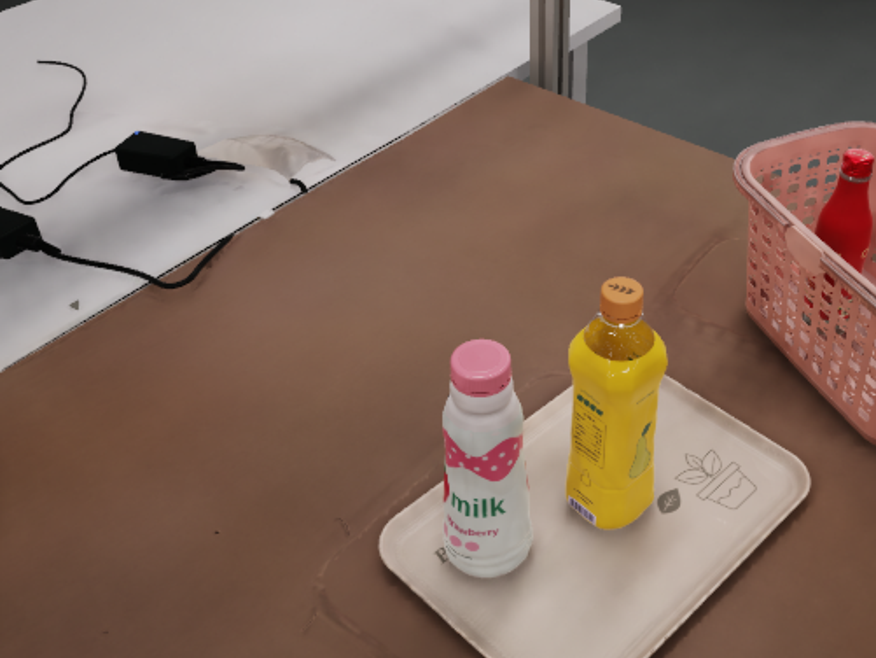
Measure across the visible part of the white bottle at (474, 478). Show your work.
Physical size ≈ 5.8 cm
Opposite edges: (444, 481), (526, 475)
Size in pixels = √((526 - 444)² + (481 - 475)²) = 82 px
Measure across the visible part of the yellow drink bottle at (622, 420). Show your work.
Physical size ≈ 6.3 cm
Opposite edges: (572, 419), (657, 421)
Size in pixels = √((657 - 572)² + (421 - 419)²) = 85 px
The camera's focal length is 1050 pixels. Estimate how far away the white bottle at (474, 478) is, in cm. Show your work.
Distance = focal length · physical size / size in pixels = 1050 · 5.8 / 82 = 74.3 cm
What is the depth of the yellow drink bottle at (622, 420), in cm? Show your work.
Distance = focal length · physical size / size in pixels = 1050 · 6.3 / 85 = 77.8 cm
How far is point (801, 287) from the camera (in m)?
0.917
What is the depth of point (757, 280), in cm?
99.0
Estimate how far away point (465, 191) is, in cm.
121.5
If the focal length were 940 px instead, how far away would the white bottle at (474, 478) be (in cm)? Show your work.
Distance = focal length · physical size / size in pixels = 940 · 5.8 / 82 = 66.5 cm
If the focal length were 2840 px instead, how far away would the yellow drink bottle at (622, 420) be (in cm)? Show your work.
Distance = focal length · physical size / size in pixels = 2840 · 6.3 / 85 = 210.5 cm
